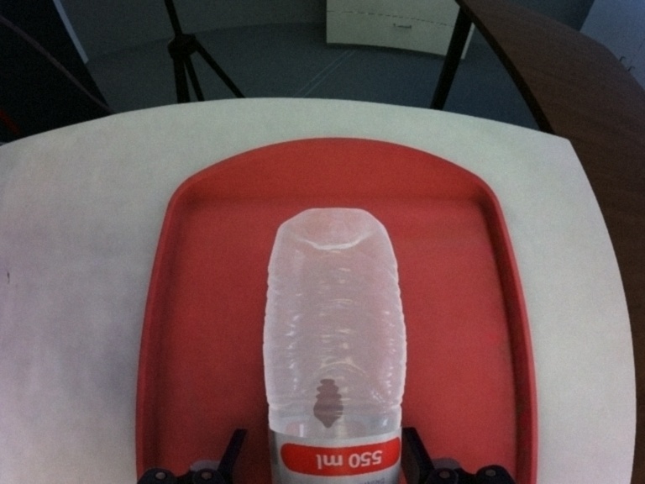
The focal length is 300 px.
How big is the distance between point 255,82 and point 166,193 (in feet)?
4.95

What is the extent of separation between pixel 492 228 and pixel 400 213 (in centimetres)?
7.5

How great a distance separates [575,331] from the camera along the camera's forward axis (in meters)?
0.18

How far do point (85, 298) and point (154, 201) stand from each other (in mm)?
104

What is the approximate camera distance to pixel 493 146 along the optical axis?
25.9cm

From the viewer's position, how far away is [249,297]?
19.2 cm

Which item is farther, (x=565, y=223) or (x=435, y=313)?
(x=565, y=223)

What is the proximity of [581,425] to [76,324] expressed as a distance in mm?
415

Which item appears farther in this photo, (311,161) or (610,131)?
(610,131)

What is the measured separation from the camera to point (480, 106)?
1.41 metres

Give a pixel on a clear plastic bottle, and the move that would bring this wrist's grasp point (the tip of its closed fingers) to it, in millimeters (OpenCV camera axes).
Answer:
(338, 253), offset (6, -101, -10)

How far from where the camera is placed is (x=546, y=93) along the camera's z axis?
0.36 metres

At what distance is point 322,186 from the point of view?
0.724ft

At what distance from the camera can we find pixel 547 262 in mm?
204

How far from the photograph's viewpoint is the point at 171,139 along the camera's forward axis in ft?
0.86

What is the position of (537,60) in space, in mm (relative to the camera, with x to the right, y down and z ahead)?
(432, -366, 419)

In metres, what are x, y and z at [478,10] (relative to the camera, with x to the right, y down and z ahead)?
(0.385, -0.572, 0.519)
